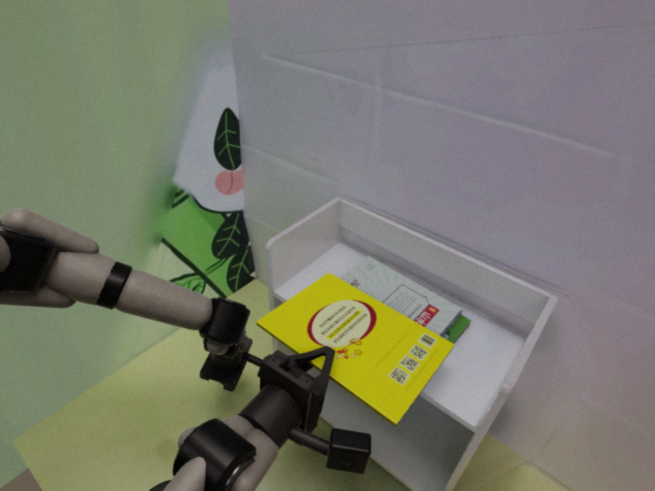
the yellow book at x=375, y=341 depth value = 21.2 in
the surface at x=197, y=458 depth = 13.1 in
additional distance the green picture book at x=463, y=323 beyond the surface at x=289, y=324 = 3.5 in
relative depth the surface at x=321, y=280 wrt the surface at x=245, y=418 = 9.0 in
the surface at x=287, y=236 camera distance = 25.8 in
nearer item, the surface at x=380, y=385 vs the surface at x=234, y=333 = the surface at x=380, y=385
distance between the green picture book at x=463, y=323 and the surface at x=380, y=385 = 8.8 in
